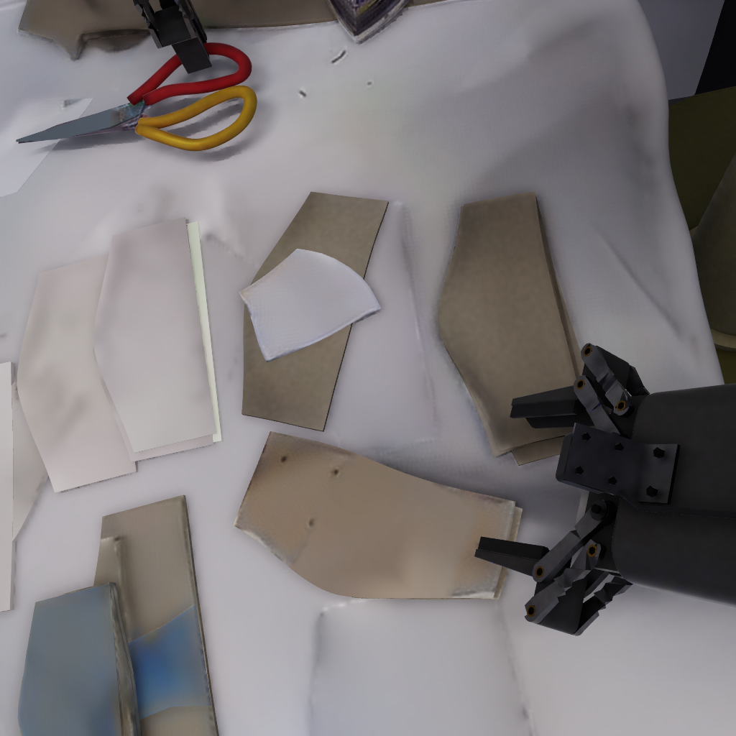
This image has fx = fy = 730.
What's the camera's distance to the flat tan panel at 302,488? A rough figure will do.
21 inches
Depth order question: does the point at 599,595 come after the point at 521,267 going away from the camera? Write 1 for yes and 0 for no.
0
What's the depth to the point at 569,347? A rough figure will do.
21 inches
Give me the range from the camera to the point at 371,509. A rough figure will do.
21 inches
